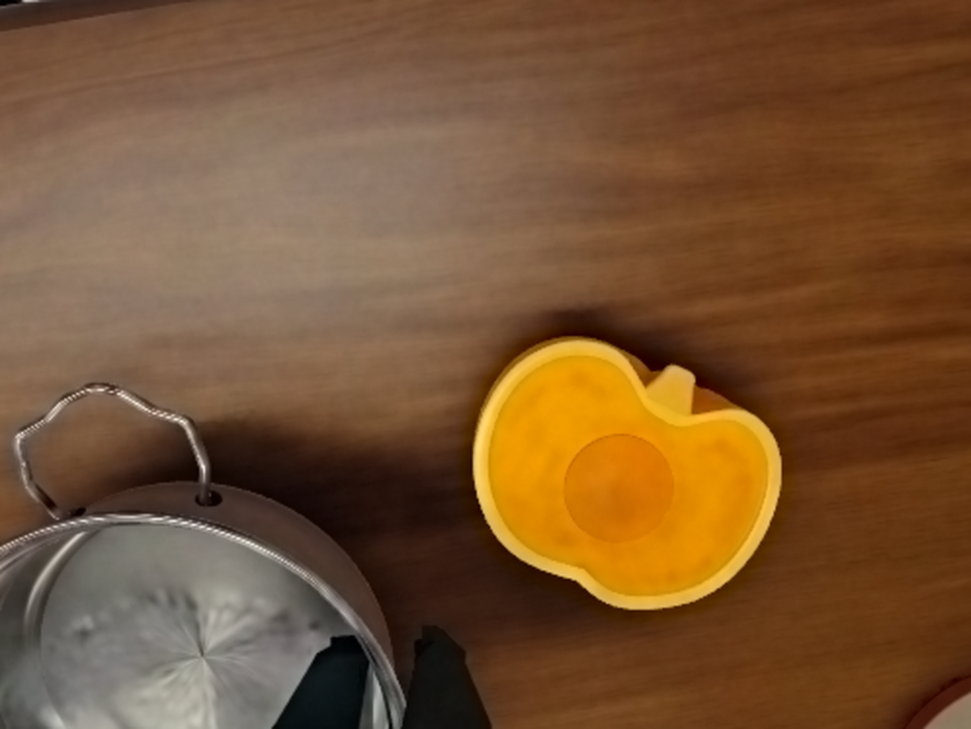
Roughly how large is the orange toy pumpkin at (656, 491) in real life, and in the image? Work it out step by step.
Physical size ≈ 6.0 cm
Endpoints: (484, 403), (757, 543)
Apparent size = √((757 - 484)² + (543 - 403)²) = 307 px
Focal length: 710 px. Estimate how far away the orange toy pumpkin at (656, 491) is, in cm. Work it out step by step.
Distance = focal length · physical size / apparent size = 710 · 6.0 / 307 = 13.9 cm
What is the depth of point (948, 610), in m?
0.170
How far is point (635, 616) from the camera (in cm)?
17.1
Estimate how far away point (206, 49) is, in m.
0.151
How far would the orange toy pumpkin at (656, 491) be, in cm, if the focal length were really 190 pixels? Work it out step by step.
Distance = focal length · physical size / apparent size = 190 · 6.0 / 307 = 3.7 cm
